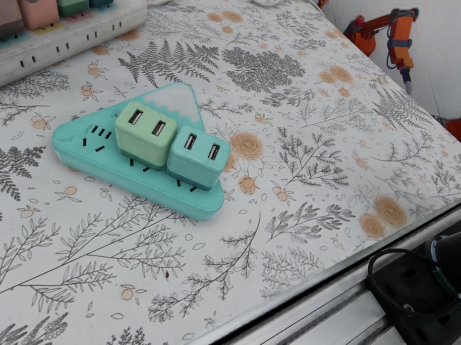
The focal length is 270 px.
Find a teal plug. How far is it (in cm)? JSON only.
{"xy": [206, 159], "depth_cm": 18.6}
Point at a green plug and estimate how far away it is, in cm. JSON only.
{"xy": [141, 130], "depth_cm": 18.6}
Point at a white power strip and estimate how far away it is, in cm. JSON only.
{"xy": [15, 60], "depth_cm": 26.7}
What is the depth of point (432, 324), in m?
0.233
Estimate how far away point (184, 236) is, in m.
0.231
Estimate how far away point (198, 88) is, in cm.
35.2
